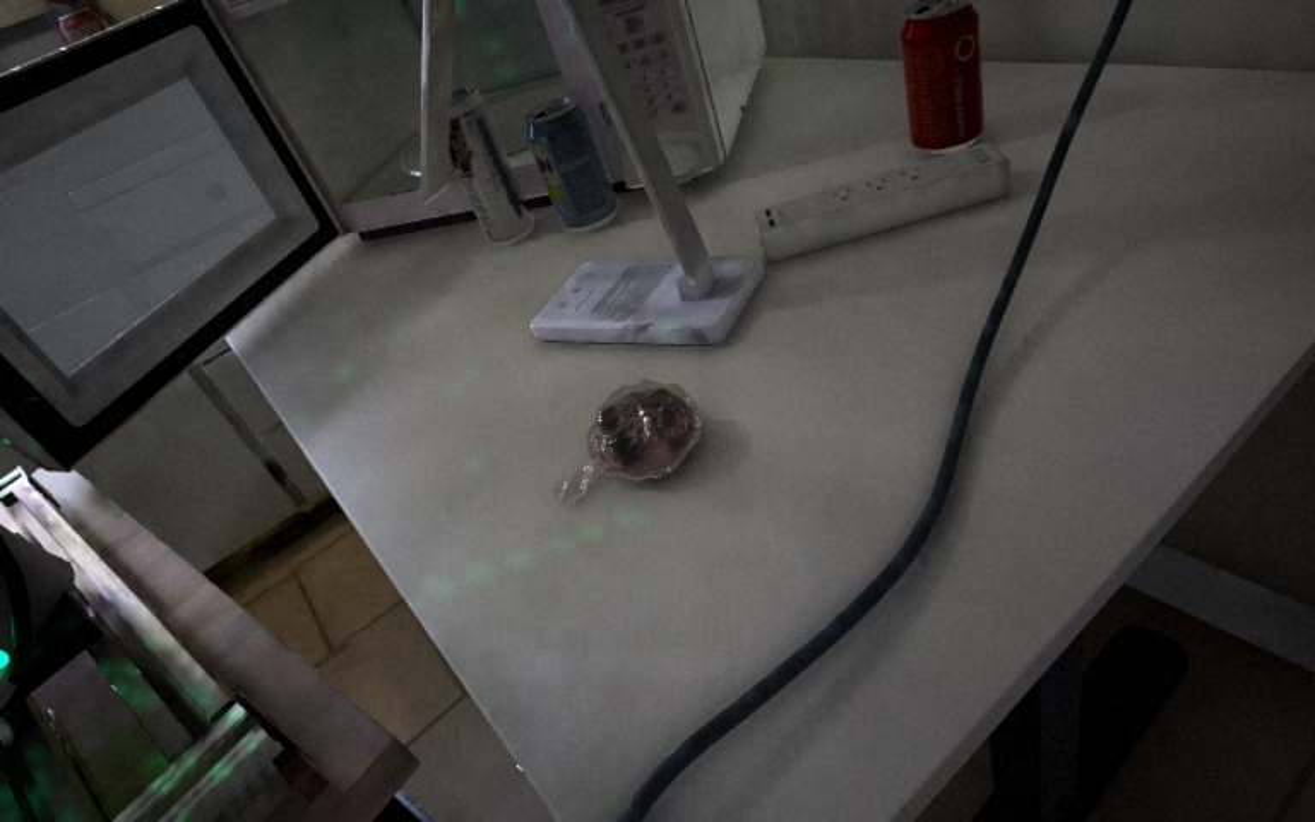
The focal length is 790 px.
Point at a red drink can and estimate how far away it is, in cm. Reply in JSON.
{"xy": [954, 112], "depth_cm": 69.3}
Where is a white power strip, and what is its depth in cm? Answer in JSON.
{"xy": [827, 228], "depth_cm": 64.5}
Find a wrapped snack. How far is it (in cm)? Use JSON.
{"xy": [661, 418], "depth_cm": 48.1}
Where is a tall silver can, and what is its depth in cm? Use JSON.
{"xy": [473, 160], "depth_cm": 80.5}
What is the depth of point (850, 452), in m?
0.466
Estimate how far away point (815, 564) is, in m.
0.411
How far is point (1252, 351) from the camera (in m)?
0.434
